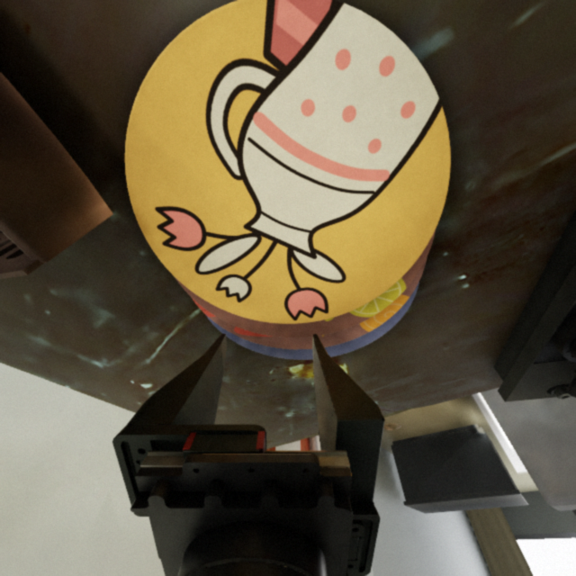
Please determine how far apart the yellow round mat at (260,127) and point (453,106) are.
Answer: roughly 8.5 centimetres
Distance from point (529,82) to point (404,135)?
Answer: Estimated: 5.6 centimetres.
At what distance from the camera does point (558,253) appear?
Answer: That's 15.2 centimetres.
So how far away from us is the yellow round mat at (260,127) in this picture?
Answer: I'd say 10.2 centimetres.
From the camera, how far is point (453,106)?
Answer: Depth: 10.8 centimetres.
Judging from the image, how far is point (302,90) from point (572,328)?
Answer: roughly 20.4 centimetres
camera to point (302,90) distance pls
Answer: Approximately 9.4 centimetres.
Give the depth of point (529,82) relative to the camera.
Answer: It's roughly 10.2 centimetres from the lens.
